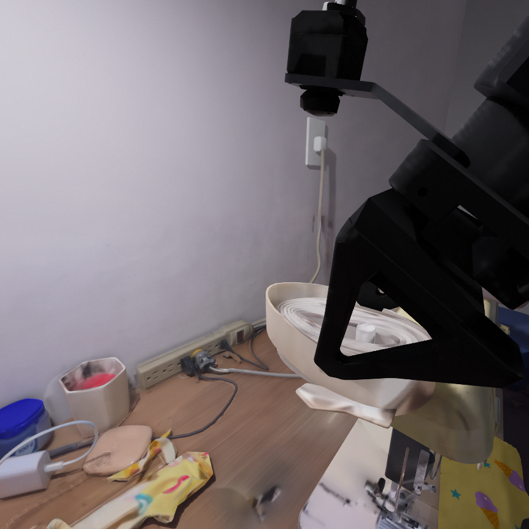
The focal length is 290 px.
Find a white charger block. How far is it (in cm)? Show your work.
Position in the image: (30, 476)
Opposite edges: (17, 455), (25, 492)
Apparent span = sqrt((25 - 17)**2 + (492 - 455)**2) = 38 px
True span ~ 4.7 cm
Distance = focal length * true span / apparent span = 290 * 4.7 / 38 = 35.9 cm
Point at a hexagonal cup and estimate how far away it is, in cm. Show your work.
Position in the image: (111, 402)
Opposite edges: (87, 361), (113, 427)
Apparent span = sqrt((113 - 87)**2 + (427 - 361)**2) = 71 px
True span ~ 11.6 cm
Distance = focal length * true span / apparent span = 290 * 11.6 / 71 = 47.4 cm
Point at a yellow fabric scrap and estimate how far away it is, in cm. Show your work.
Position in the image: (182, 480)
Opposite edges: (136, 484), (160, 521)
Apparent span = sqrt((160 - 136)**2 + (521 - 484)**2) = 44 px
True span ~ 5.4 cm
Distance = focal length * true span / apparent span = 290 * 5.4 / 44 = 35.6 cm
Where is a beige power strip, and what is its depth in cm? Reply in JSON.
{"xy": [151, 376], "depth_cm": 55.2}
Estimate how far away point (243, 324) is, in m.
0.71
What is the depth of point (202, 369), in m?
0.59
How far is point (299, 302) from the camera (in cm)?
19.4
